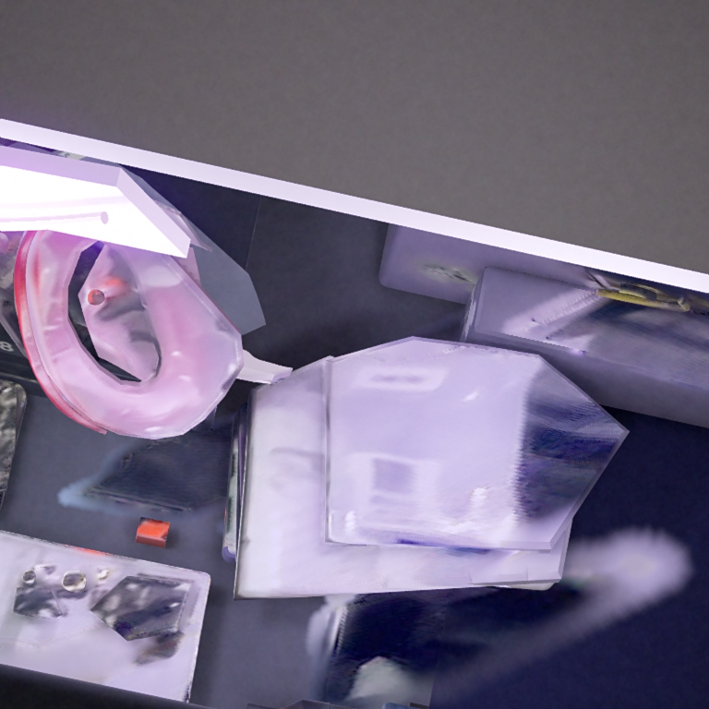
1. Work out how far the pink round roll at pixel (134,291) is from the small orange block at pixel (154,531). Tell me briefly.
roughly 16 cm
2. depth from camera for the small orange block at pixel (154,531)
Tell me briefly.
134 cm, roughly.
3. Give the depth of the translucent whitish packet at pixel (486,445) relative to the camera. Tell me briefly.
About 133 cm from the camera.
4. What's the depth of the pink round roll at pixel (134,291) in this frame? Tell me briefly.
124 cm from the camera.
